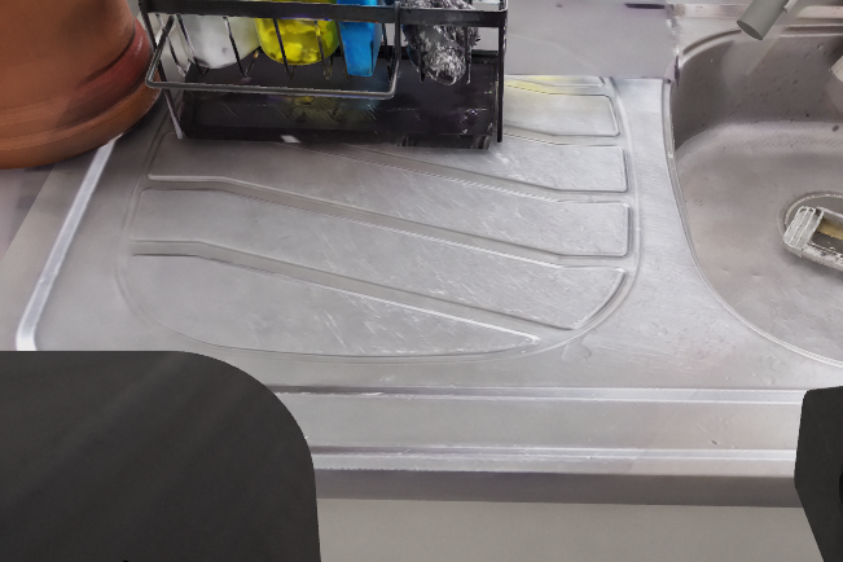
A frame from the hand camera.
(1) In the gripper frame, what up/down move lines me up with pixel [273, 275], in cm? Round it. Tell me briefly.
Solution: Move 5 cm down.
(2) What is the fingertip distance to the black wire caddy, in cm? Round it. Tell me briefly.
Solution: Around 45 cm, I'd say.
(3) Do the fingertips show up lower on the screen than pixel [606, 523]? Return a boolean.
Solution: False.
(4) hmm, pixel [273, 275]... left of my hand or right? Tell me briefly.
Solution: My answer: left.
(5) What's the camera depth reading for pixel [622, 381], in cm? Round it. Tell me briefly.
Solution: Approximately 46 cm.
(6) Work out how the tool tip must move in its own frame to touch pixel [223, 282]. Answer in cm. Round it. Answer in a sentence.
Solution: Go 16 cm to the left, 6 cm down and 39 cm forward.
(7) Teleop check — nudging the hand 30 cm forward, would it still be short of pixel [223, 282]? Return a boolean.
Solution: True
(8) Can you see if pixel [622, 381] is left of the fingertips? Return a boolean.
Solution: False
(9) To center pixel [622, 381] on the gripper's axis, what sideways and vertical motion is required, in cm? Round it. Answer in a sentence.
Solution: The gripper should go 8 cm to the right and 10 cm down.
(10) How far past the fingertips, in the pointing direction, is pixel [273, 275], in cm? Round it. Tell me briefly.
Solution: Looks like 39 cm.
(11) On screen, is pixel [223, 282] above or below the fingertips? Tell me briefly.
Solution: Pixel [223, 282] appears above the fingertips in the photo.
